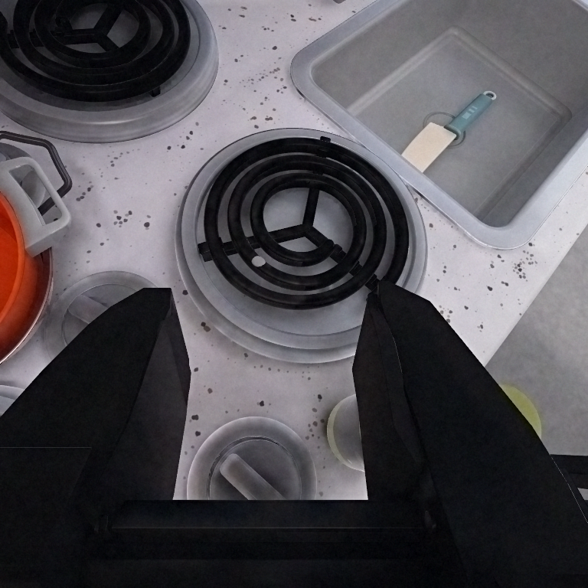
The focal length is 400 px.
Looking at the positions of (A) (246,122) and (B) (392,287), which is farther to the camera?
(A) (246,122)

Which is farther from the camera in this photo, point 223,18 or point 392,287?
point 223,18

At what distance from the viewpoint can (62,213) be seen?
0.491 ft

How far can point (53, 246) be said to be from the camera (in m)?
0.19

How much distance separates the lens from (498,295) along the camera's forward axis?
0.726ft

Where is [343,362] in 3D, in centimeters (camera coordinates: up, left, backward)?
(-3.3, -2.4, -19.5)

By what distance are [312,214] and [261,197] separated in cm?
2.8

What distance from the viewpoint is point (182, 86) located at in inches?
8.79

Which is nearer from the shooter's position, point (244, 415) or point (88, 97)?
point (244, 415)

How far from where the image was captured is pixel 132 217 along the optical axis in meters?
0.20

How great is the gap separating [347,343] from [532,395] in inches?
33.47

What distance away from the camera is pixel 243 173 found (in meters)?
0.21

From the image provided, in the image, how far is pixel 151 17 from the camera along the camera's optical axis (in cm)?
24.4

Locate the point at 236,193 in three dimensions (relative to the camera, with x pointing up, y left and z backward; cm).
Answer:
(4.9, 2.8, -19.6)

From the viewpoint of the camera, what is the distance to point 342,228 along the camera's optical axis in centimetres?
21.3

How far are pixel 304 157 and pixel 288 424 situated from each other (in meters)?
0.13

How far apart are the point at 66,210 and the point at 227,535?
14.1 centimetres
